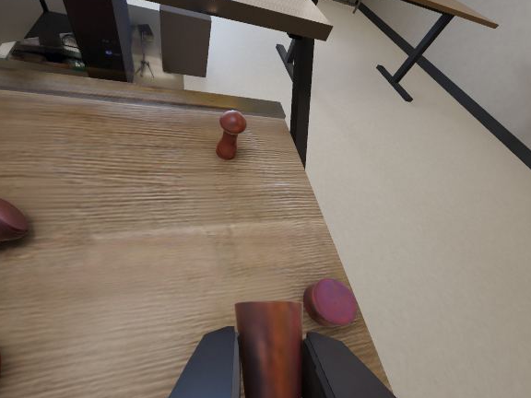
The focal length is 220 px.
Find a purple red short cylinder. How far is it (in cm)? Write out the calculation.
Position in the image: (343, 308)
Endpoints: (306, 311), (352, 295)
Span in pixels = sqrt((352 - 306)^2 + (311 - 295)^2) = 49 px
True span: about 4.2 cm
Depth = focal length * true span / span in pixels = 220 * 4.2 / 49 = 18.9 cm
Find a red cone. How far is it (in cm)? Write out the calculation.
Position in the image: (269, 331)
Endpoints: (240, 357), (302, 357)
Span in pixels = 302 - 240 = 62 px
True span: about 2.0 cm
Depth = focal length * true span / span in pixels = 220 * 2.0 / 62 = 7.1 cm
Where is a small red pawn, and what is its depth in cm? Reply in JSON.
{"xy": [225, 146], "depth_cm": 25.1}
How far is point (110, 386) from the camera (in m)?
0.137
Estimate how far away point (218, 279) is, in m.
0.188
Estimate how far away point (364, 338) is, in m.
0.190
